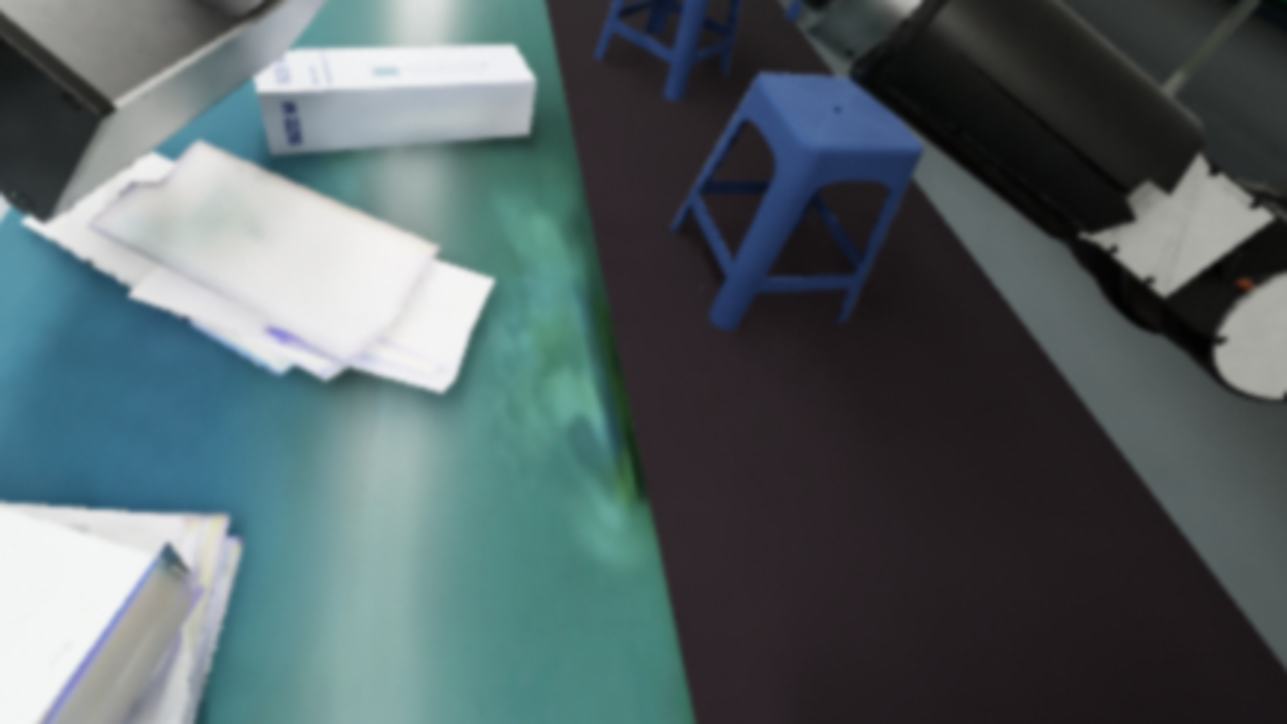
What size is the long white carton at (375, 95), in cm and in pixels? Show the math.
Physical size ≈ 17.4 cm
Opposite edges: (259, 105), (535, 83)
Apparent size = √((535 − 259)² + (105 − 83)²) = 277 px
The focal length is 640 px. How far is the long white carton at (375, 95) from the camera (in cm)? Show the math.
Depth = focal length × physical size / apparent size = 640 × 17.4 / 277 = 40.2 cm
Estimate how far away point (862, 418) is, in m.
1.31
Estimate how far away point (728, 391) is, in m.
1.29
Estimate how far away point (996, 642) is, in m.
1.04
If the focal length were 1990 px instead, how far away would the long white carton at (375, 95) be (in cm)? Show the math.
Depth = focal length × physical size / apparent size = 1990 × 17.4 / 277 = 125.0 cm
